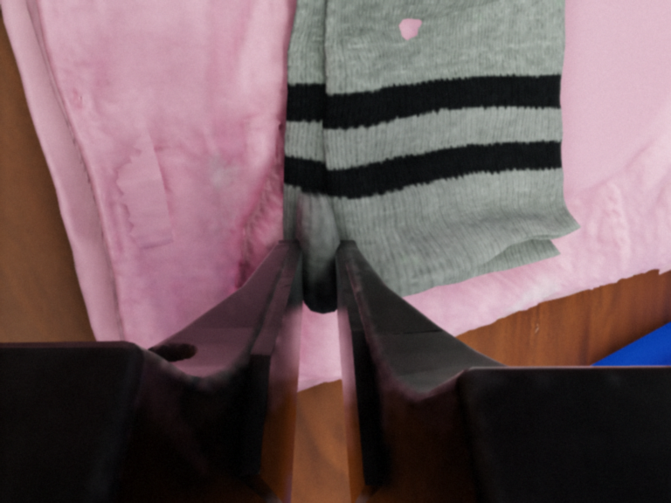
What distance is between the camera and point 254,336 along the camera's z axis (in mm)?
82

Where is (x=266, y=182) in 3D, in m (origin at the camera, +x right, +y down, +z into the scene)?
(-0.019, -0.019, 0.152)

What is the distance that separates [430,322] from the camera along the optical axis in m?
0.089

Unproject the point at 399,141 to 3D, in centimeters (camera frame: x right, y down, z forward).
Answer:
(1.7, -2.9, 14.7)

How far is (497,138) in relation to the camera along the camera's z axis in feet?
0.535

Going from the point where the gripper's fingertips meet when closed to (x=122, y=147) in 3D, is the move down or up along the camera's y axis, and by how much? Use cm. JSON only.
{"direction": "up", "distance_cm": 1.9}

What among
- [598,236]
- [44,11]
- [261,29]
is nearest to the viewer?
[44,11]

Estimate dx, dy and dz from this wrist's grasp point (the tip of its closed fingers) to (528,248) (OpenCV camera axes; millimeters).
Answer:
(65, 3, 33)

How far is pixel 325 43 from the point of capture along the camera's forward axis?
133 millimetres

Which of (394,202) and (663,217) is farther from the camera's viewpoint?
(663,217)

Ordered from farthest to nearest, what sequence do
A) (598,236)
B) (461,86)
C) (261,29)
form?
(598,236) → (461,86) → (261,29)

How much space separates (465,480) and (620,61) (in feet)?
0.625

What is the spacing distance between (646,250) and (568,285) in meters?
0.040

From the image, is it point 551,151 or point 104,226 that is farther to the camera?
point 551,151

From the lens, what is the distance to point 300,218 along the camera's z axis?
0.457 feet

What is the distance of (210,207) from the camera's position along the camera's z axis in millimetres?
139

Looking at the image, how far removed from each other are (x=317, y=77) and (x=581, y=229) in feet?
0.396

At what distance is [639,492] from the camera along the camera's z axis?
0.030m

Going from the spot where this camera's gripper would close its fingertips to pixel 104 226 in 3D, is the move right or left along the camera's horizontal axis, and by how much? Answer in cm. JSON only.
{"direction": "left", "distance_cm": 4.8}

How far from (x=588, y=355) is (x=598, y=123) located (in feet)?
0.381

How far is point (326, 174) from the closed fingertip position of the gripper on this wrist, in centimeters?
1.6

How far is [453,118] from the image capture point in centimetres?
15.4

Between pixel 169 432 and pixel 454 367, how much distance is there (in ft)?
0.127

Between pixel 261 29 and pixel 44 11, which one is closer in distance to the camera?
pixel 44 11

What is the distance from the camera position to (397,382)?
60mm

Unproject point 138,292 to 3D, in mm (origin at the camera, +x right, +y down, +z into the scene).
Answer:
(-50, 10, 141)

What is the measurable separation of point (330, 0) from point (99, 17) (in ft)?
0.164
